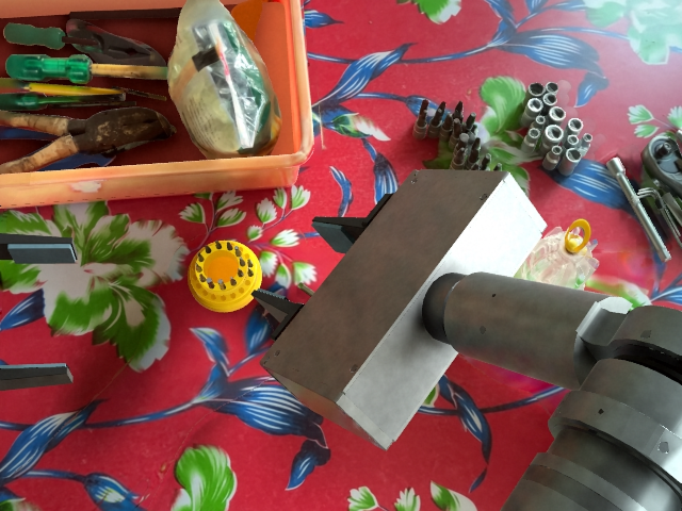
* **the yellow bit holder at column 210, row 269 distance from the ratchet wrench at column 659, row 153:** 14.2 inches
* **distance camera to the steel socket at column 532, row 114:** 24.7 inches
* **the ratchet wrench at column 659, row 153 depth estimate:** 24.3 inches
* **3D dist the rusty pliers at column 131, row 120 to the green handled screwdriver at column 81, row 69:** 2.5 inches
* **depth at the yellow bit holder at column 210, row 269:** 23.2 inches
* **nearer item, the spot at pixel column 523, row 480 vs the green handled screwdriver at column 81, row 69:** The spot at pixel column 523, row 480
